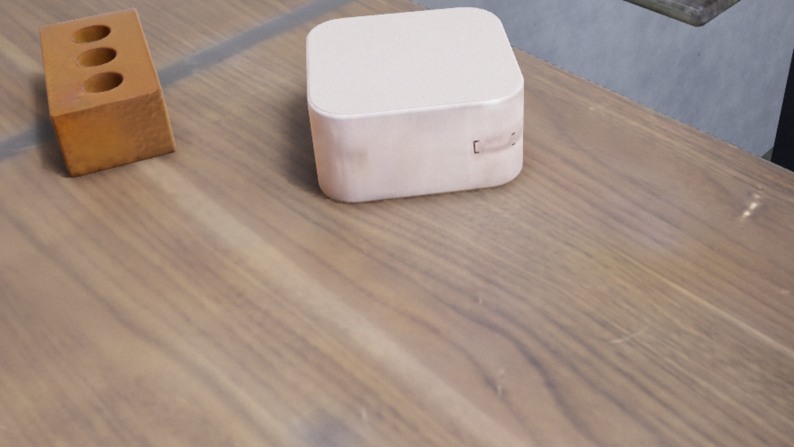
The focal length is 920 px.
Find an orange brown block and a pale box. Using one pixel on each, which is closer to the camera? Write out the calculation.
Orange brown block: at (89, 75), depth ≈ 48.1 cm
Pale box: at (379, 142), depth ≈ 43.1 cm
Comparison: 43.1 < 48.1
Closer to the camera: pale box
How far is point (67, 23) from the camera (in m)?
0.529
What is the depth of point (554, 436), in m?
0.337
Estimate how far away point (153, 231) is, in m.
0.437
